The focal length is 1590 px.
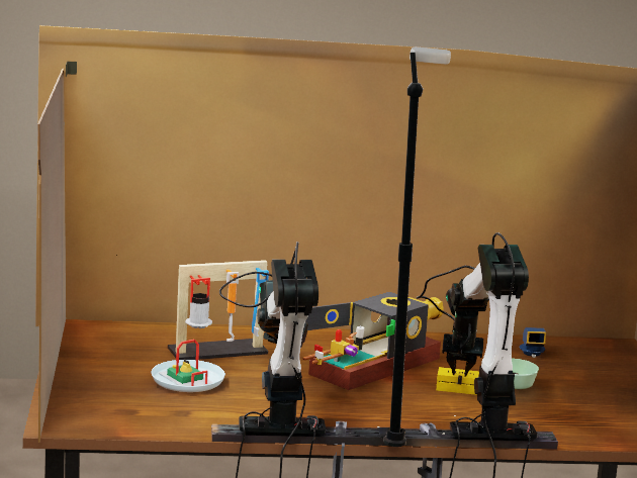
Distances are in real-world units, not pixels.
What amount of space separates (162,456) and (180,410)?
1.630 metres

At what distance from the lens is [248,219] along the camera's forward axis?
14.334 feet

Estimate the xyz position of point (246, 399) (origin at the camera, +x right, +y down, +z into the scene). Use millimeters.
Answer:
(-178, 397, 3927)

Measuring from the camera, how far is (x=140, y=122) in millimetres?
4270

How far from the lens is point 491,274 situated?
3631 mm

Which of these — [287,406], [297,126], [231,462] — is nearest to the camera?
[287,406]

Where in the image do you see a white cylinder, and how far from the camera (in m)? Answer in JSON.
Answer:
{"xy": [202, 319], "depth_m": 4.097}

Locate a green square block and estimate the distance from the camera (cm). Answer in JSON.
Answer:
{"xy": [178, 373], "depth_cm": 399.5}

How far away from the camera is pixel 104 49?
4.208 meters

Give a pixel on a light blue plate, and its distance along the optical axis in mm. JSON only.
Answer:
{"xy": [214, 373], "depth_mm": 4068}

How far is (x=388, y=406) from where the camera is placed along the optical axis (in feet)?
12.926

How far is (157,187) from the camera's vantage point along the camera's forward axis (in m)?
4.324

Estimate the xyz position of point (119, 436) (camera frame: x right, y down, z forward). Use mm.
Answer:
(-458, 454, 3667)

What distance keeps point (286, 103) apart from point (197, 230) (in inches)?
16.92

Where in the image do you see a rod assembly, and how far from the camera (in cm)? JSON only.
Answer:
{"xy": [339, 351], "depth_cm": 404.5}

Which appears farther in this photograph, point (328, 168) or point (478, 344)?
point (328, 168)

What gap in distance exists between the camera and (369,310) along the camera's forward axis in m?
4.228

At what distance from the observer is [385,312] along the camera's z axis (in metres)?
4.109

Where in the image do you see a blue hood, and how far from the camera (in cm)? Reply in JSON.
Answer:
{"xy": [531, 344], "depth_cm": 433.0}

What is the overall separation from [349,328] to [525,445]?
873 millimetres

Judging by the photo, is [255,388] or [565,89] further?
[565,89]

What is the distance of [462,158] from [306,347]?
26.40 inches
